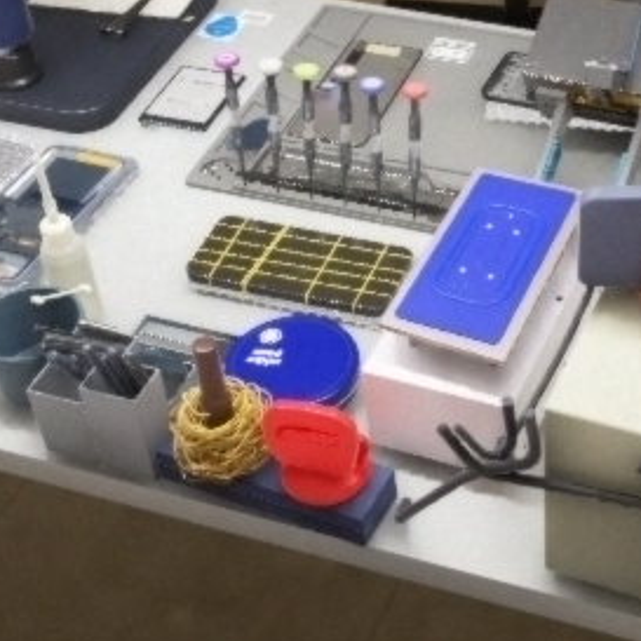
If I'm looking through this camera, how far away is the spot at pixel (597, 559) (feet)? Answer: 2.8 ft
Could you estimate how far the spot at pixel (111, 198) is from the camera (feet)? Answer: 4.0 ft
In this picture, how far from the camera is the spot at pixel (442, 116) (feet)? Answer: 4.1 ft
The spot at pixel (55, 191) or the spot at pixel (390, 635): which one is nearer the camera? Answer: The spot at pixel (55, 191)
